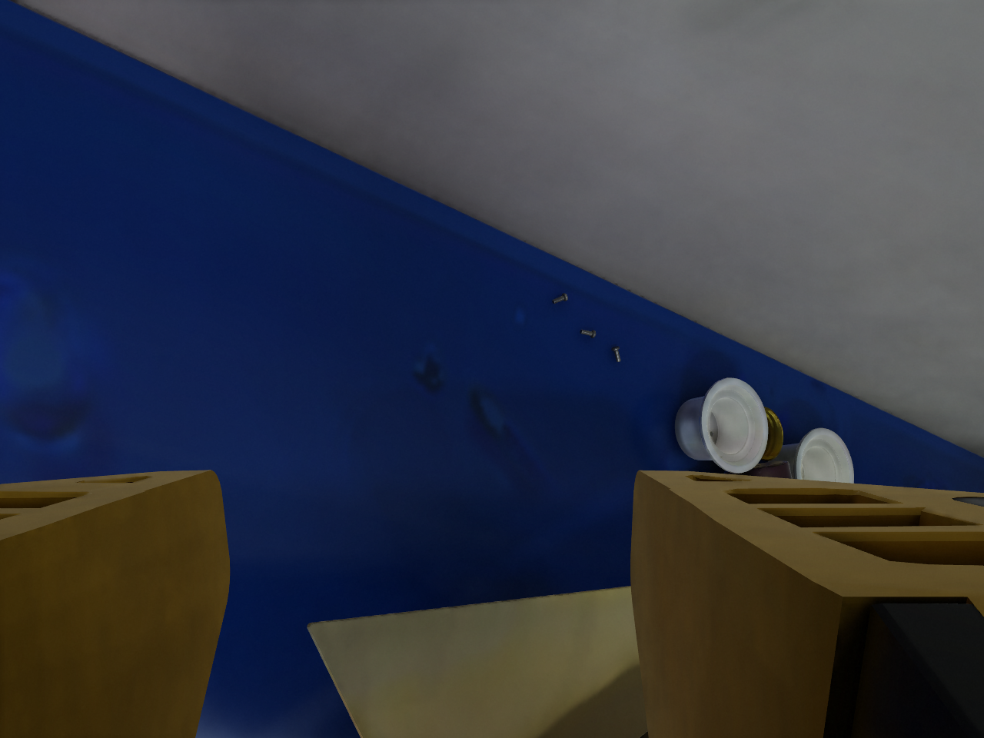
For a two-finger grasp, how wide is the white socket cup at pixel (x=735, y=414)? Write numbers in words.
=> Forty-seven millimetres.
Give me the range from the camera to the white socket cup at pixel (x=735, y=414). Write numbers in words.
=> Four hundred ninety millimetres.
